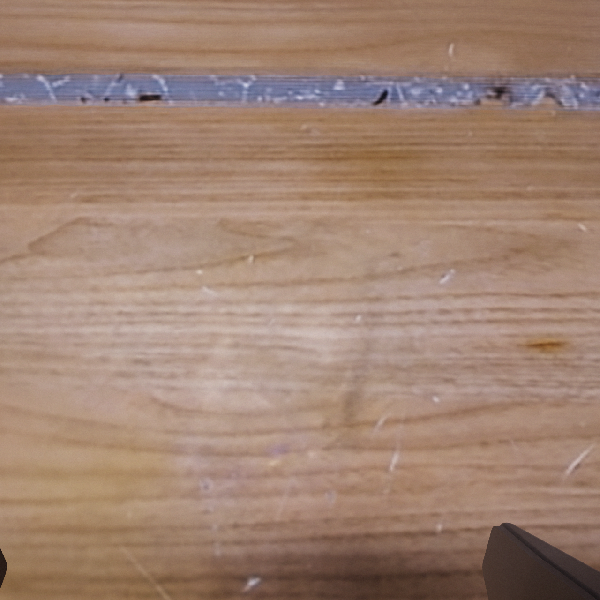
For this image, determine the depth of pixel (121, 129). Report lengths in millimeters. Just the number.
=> 342
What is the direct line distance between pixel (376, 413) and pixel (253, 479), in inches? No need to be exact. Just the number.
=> 2
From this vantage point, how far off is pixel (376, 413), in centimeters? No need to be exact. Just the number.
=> 28
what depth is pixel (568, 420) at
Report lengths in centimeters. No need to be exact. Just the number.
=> 28
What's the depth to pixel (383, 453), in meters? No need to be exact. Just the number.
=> 0.27
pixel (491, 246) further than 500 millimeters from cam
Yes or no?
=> No.
